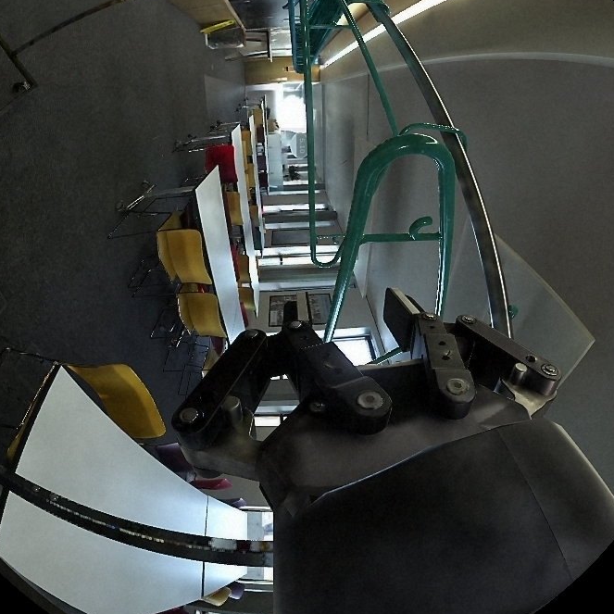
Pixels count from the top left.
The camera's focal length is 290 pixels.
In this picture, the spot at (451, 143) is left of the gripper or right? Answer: Right
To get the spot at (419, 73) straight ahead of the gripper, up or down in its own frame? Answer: Up
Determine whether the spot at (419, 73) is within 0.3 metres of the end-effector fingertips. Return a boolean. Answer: False
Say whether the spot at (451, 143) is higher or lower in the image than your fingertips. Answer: Higher
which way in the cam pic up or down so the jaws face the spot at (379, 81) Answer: Up
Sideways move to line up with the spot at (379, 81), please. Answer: Right: 0.075 metres
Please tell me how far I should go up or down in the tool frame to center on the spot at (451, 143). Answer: Up: 0.133 metres
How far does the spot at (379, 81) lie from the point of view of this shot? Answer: Approximately 0.283 metres
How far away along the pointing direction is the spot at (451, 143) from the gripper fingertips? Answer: Approximately 0.215 metres
